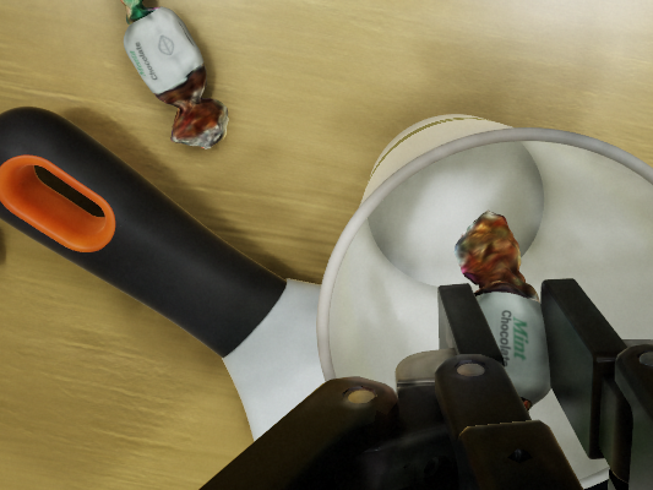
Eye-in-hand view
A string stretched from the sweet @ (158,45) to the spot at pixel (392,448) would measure 0.165 metres.
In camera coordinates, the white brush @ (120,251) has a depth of 0.239 metres.
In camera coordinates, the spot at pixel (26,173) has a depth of 0.242 metres.
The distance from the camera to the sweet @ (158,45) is 0.241 metres.
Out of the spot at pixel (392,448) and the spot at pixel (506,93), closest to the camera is the spot at pixel (392,448).
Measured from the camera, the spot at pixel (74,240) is 0.238 metres away.
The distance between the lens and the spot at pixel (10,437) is 0.304 metres.
